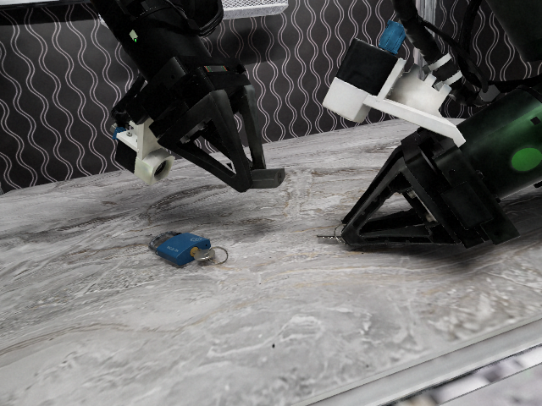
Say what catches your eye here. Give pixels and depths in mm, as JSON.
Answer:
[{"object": "blue padlock", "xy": [178, 246], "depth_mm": 264}, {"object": "key", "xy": [198, 255], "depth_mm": 256}, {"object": "white wire mesh basket", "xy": [285, 5], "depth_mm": 633}]

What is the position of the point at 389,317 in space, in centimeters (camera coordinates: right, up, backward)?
(7.1, -6.9, -17.4)

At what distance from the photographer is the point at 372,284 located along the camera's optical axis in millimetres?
203

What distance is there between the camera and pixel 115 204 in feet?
1.530

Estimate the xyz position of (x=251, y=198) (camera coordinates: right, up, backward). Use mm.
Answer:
(-28, 6, -403)

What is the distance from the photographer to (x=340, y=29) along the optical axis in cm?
80.5

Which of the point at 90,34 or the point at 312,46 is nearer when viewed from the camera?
the point at 90,34

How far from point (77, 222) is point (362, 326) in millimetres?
407

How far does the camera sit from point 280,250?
26.2cm

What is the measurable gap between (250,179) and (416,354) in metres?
0.163

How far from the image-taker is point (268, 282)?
0.222m

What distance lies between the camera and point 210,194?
1.451 feet

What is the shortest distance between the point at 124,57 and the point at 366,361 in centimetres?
81.8

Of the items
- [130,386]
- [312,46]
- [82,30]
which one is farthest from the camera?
[312,46]

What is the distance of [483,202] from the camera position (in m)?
0.159

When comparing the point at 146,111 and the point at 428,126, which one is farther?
the point at 146,111

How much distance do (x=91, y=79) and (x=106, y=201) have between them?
40.2cm

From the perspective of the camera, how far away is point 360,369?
146 mm
